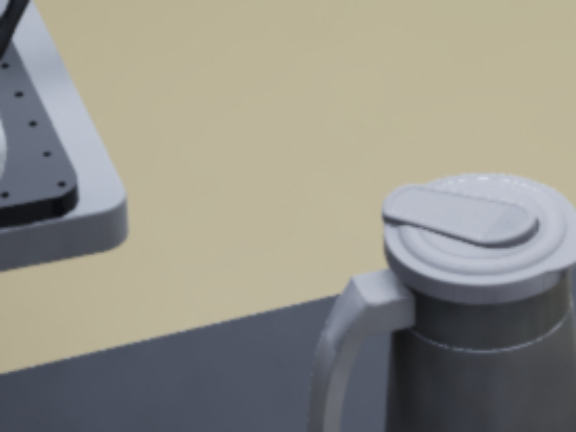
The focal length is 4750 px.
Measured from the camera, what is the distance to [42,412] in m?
2.409

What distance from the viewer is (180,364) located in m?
2.438

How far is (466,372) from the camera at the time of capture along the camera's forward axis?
2.083 meters

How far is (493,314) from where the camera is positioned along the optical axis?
81.35 inches

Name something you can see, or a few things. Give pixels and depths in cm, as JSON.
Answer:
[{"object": "light grey lid", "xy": [460, 216], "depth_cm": 208.7}]

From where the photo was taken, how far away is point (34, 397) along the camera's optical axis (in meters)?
2.419

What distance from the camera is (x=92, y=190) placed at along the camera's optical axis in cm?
249.3

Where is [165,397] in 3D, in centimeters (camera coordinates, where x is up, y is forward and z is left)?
(-9.2, 241.5, 6.2)

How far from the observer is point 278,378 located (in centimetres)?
242.5

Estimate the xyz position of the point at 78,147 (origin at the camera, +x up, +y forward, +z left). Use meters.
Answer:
(0.037, 2.529, 0.112)

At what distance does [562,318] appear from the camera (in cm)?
209.3

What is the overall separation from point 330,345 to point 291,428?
30.5 cm
